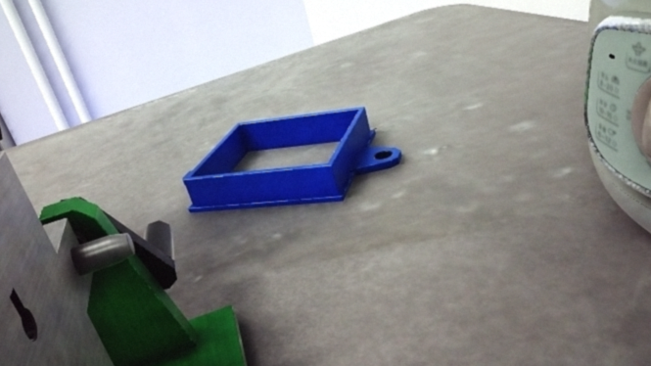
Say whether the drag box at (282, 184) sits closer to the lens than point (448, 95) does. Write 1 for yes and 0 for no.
1
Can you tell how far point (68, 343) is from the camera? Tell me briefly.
Point (68, 343) sits about 21.1 centimetres away.
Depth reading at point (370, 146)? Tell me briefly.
That's 49.2 centimetres.
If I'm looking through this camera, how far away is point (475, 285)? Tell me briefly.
It's 30.9 centimetres away.
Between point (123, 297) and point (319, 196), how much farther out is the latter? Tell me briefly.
About 14.5 centimetres further away.
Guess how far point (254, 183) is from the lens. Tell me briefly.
Around 43.7 centimetres.
